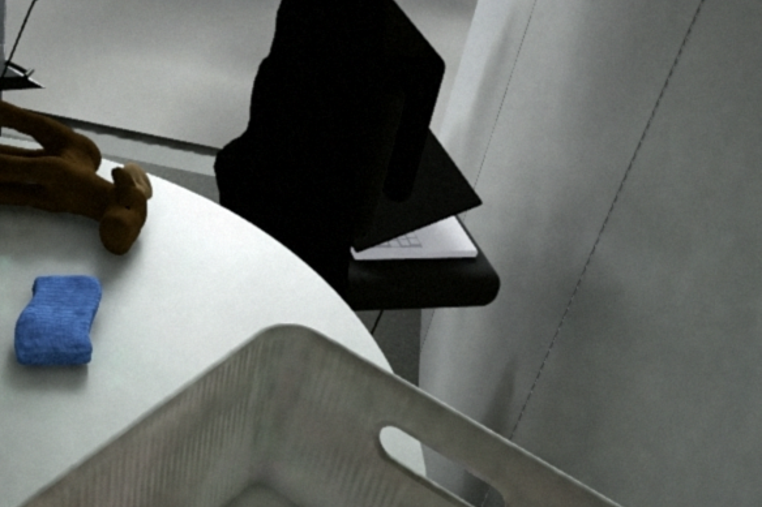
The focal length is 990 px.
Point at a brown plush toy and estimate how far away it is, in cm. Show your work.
Pixel: (61, 151)
Endpoints: (43, 211), (74, 131)
Apparent span = √((74 - 43)² + (211 - 131)²) = 86 px
True span ≈ 9.3 cm
Depth = focal length · true span / apparent span = 990 · 9.3 / 86 = 107.1 cm
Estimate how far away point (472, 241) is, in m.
1.67
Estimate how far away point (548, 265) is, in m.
1.49
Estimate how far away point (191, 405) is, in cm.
62.8
